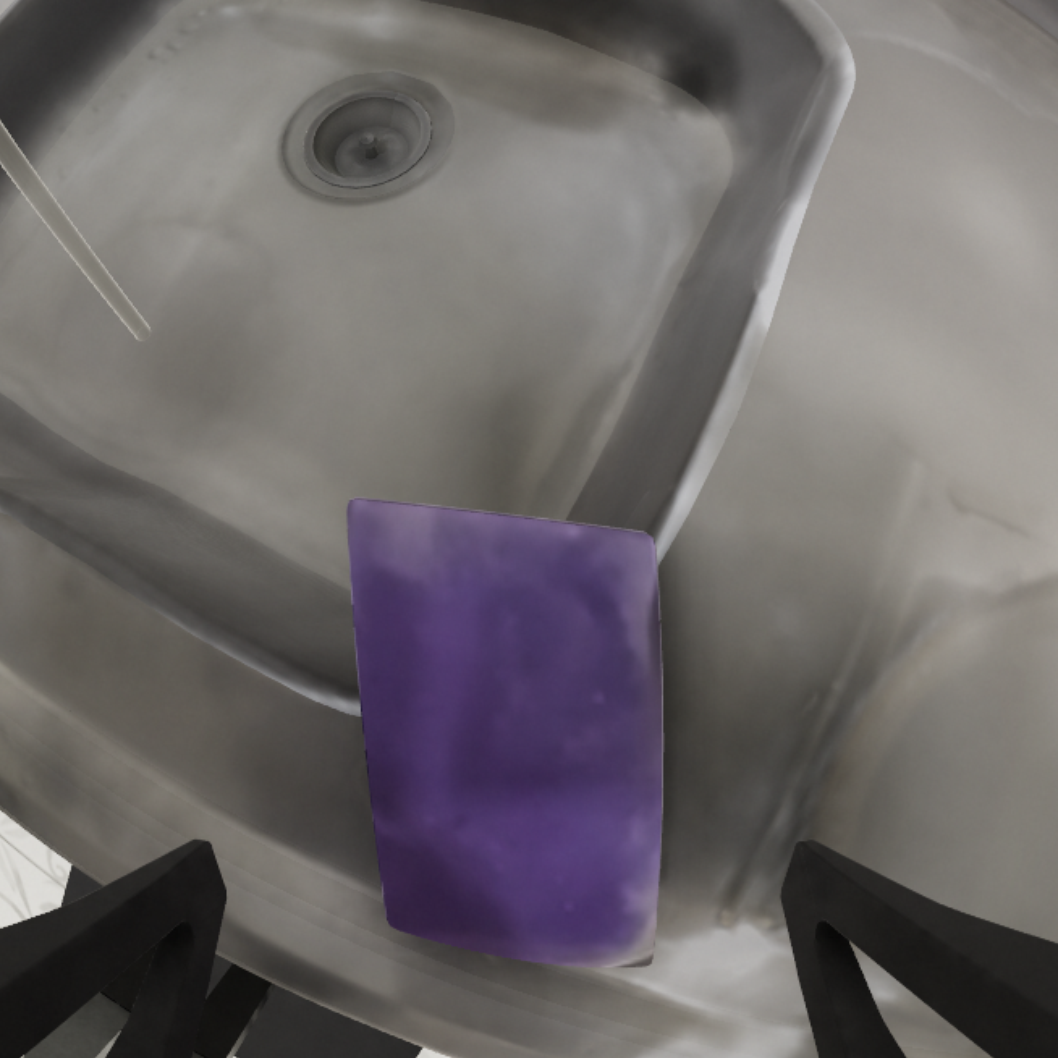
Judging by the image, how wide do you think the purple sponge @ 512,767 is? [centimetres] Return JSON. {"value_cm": 7.2}
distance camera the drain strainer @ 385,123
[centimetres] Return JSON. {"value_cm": 32.1}
